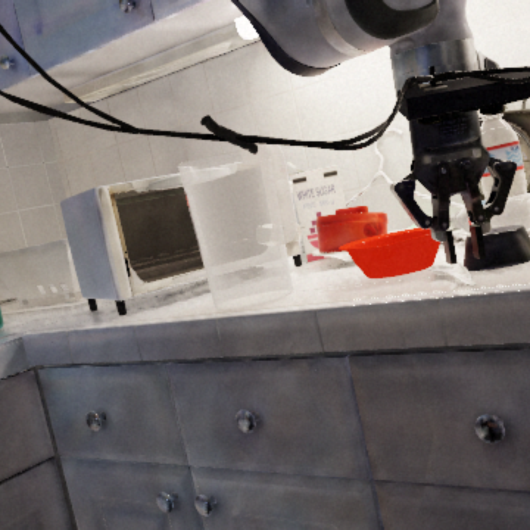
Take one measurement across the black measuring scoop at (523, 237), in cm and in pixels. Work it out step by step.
Actual size ≈ 4.5 cm
Edges: (521, 225), (529, 261)
Apparent size = √((529 − 521)² + (261 − 225)²) = 37 px
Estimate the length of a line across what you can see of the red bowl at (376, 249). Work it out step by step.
Actual size ≈ 11.5 cm
Edges: (354, 262), (440, 245)
Apparent size = √((440 − 354)² + (262 − 245)²) = 88 px
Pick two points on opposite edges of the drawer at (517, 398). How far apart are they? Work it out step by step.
Actual size ≈ 15.2 cm
Edges: (515, 347), (521, 490)
Apparent size = √((521 − 515)² + (490 − 347)²) = 143 px
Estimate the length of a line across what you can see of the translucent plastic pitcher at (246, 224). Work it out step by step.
Actual size ≈ 20.4 cm
Edges: (228, 151), (266, 301)
Apparent size = √((266 − 228)² + (301 − 151)²) = 155 px
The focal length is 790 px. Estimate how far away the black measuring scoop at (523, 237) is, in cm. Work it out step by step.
Depth = focal length × actual size ÷ apparent size = 790 × 4.5 ÷ 37 = 96.1 cm
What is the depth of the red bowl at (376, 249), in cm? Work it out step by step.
Depth = focal length × actual size ÷ apparent size = 790 × 11.5 ÷ 88 = 103.2 cm
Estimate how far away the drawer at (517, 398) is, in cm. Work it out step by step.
Depth = focal length × actual size ÷ apparent size = 790 × 15.2 ÷ 143 = 84.0 cm
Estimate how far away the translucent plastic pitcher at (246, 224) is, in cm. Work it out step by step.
Depth = focal length × actual size ÷ apparent size = 790 × 20.4 ÷ 155 = 104.0 cm
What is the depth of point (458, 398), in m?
0.827
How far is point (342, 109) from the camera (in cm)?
155.6
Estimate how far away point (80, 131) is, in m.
2.040
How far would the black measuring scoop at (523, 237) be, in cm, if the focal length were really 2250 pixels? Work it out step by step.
Depth = focal length × actual size ÷ apparent size = 2250 × 4.5 ÷ 37 = 273.6 cm
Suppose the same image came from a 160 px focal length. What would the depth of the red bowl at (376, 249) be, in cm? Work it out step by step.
Depth = focal length × actual size ÷ apparent size = 160 × 11.5 ÷ 88 = 20.9 cm
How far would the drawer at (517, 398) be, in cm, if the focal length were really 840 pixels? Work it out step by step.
Depth = focal length × actual size ÷ apparent size = 840 × 15.2 ÷ 143 = 89.3 cm
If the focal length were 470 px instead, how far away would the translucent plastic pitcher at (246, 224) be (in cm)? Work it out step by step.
Depth = focal length × actual size ÷ apparent size = 470 × 20.4 ÷ 155 = 61.9 cm
